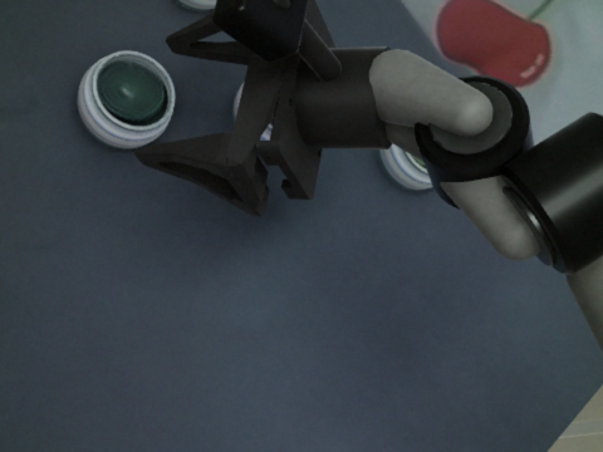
Operator: If you measured straight from the round white pot at x=132, y=118 to the spot at x=486, y=226 with a ruler, what would you get? No need to be exact.
Robot: Just about 0.27 metres.
Operator: For my depth test, please say which of the round white pot at x=132, y=118 and the spot at x=574, y=219 is the farther object.
Robot: The more distant is the round white pot at x=132, y=118.
Operator: What's the distance between the spot at x=93, y=77 and the spot at x=263, y=187? No need to be exact.
Robot: Straight line: 0.16 metres.
Operator: i need the depth for the spot at x=486, y=226
No need to be exact.
Robot: Around 0.46 metres.
